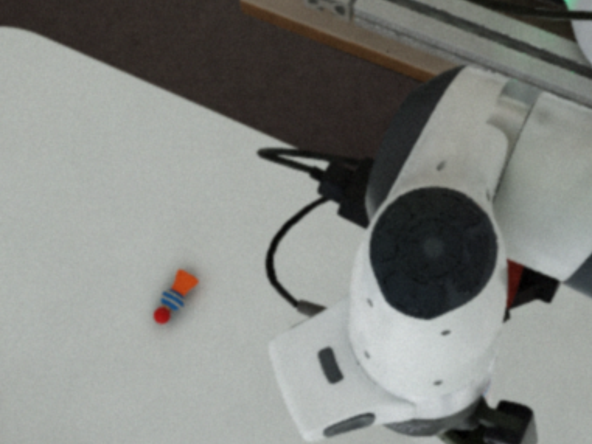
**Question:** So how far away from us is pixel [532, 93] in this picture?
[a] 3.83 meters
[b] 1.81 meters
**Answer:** [b]

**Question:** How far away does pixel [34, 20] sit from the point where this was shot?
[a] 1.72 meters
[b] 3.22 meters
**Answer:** [b]

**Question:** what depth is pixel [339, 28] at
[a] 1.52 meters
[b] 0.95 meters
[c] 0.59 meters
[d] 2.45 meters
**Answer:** [d]

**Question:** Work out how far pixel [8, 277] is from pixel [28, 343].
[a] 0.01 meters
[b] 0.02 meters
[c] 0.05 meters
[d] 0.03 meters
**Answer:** [c]

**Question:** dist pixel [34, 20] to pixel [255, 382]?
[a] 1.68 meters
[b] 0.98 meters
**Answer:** [b]

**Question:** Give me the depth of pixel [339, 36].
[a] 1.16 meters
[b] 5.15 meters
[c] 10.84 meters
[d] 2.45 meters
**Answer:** [d]

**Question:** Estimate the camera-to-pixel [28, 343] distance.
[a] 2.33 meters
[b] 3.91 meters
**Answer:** [a]

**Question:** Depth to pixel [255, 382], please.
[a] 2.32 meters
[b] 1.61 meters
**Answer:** [a]

